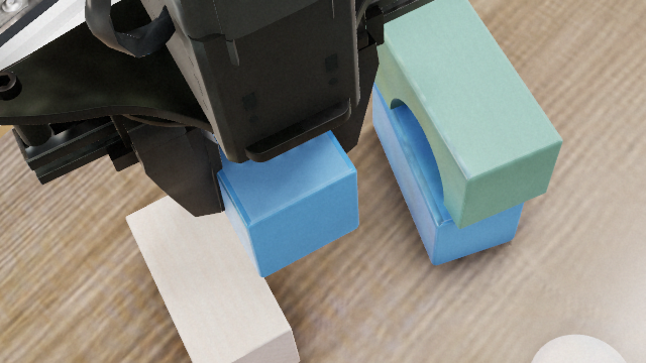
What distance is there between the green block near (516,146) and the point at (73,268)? 15.6 centimeters
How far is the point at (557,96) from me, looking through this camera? 32.6 centimeters
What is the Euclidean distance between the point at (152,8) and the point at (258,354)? 12.4 centimeters
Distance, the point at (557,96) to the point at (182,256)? 14.9 centimeters
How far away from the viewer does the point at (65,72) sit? 17.6 centimeters
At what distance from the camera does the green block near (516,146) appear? 24.7 centimeters
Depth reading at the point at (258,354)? 26.0 centimeters
